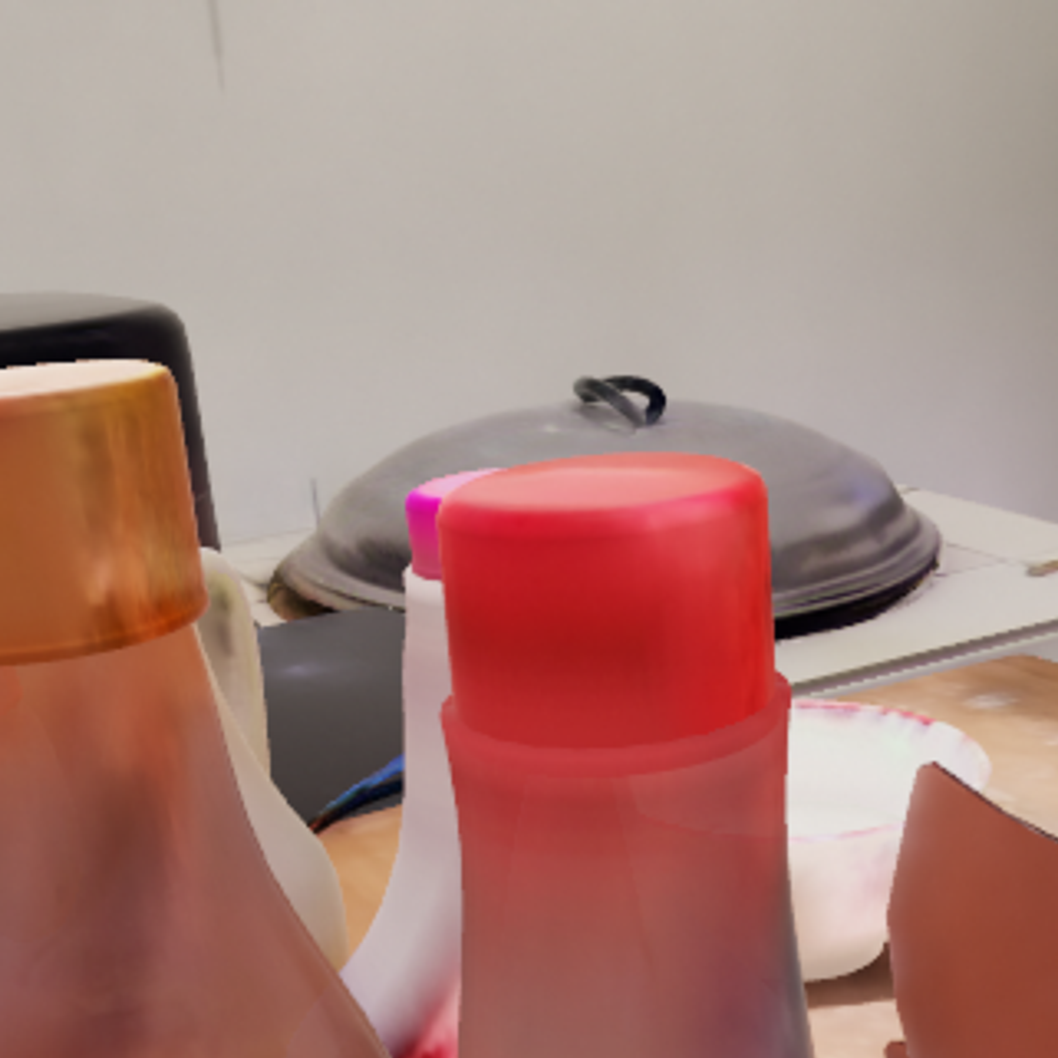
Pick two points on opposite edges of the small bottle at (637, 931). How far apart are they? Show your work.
Actual span ~ 2.8 cm
Edge pixels: (461, 935), (793, 928)
Apparent span = sqrt((793 - 461)**2 + (935 - 928)**2) = 332 px
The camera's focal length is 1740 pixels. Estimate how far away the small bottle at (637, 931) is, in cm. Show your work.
Depth = focal length * actual span / apparent span = 1740 * 2.8 / 332 = 14.7 cm
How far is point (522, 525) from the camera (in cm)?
13.3
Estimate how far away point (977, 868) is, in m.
0.138
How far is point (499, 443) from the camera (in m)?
1.409
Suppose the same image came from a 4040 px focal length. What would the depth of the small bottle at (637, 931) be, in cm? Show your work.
Depth = focal length * actual span / apparent span = 4040 * 2.8 / 332 = 34.1 cm
